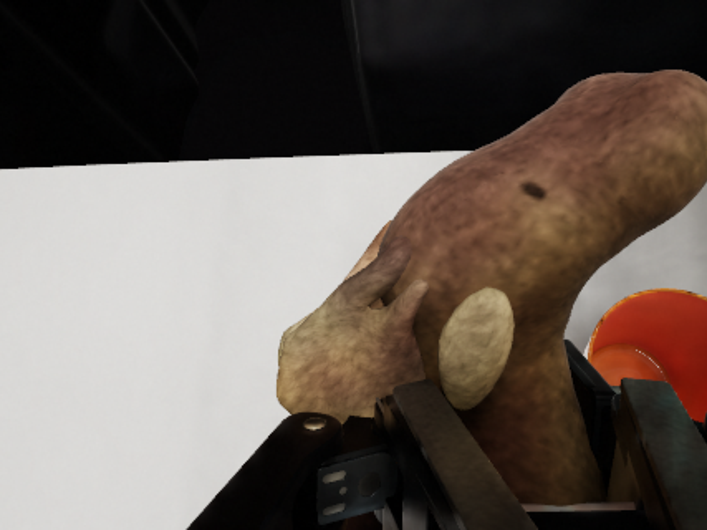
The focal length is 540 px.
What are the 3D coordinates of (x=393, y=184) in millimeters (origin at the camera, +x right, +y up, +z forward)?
(29, 59, 396)

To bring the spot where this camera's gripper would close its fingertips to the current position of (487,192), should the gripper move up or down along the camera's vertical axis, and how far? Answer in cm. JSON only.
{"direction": "up", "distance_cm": 4.7}

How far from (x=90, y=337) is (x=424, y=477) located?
36.9cm

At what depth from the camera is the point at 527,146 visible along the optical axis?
0.121 meters

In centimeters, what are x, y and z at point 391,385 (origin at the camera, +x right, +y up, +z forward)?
(0.9, -2.8, 12.5)

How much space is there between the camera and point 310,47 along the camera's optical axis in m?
1.384

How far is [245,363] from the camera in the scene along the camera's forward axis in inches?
14.69

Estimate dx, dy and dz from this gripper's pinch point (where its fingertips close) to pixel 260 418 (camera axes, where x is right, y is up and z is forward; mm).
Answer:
(-100, -69, 190)

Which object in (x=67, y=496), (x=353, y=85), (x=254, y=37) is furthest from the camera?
(x=254, y=37)

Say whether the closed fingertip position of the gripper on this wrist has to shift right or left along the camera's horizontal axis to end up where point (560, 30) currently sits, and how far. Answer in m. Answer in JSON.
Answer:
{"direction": "right", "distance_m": 0.100}

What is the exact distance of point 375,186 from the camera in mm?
398

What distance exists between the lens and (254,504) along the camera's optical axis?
0.093 meters

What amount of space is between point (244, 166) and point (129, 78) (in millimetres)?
869

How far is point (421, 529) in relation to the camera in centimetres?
9.7

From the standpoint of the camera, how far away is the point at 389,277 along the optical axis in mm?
119

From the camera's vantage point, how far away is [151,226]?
0.421m

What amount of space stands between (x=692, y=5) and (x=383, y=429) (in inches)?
14.74

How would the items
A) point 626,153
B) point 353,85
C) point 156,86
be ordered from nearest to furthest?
1. point 626,153
2. point 156,86
3. point 353,85

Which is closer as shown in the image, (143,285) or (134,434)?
(134,434)

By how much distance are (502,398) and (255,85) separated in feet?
4.501

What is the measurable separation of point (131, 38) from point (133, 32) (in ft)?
0.045

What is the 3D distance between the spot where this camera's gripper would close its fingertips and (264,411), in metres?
0.224

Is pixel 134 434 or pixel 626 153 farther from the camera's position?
pixel 134 434

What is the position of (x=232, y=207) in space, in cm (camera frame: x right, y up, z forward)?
(-9.1, 4.3, 41.3)

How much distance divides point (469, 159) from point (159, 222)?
34.1 cm

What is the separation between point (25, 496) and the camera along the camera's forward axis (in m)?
0.371
